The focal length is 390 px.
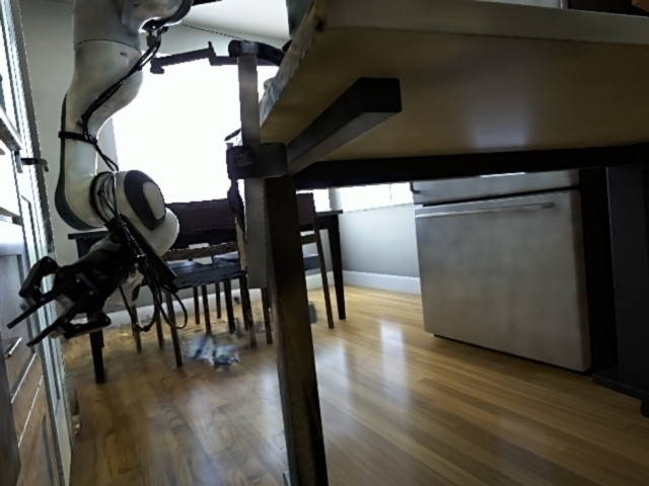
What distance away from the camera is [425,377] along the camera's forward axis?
1.551m

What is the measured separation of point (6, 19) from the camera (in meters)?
1.150

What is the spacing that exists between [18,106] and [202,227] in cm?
92.5

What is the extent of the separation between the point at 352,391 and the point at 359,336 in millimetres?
680

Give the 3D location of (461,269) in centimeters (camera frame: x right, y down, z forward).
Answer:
(62.0, 12.1, 173.9)

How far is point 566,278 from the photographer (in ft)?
4.467

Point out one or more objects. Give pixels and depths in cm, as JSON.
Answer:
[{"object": "dining table", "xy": [319, 215], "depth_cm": 242.9}, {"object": "chair", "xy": [315, 261], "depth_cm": 236.8}]

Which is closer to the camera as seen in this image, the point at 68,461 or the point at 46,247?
the point at 68,461

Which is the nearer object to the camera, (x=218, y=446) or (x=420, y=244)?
(x=218, y=446)

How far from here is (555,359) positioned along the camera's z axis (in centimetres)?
142.9

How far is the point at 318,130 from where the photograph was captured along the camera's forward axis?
43.4cm

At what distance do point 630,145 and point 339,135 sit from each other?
1050 mm

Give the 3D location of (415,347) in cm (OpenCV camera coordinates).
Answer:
(44.6, 51.6, 189.6)

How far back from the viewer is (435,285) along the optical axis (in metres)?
1.883

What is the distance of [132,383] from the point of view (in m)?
1.818

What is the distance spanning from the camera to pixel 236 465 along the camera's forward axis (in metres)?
1.100

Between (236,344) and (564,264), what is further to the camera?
(236,344)

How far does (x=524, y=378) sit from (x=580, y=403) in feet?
0.741
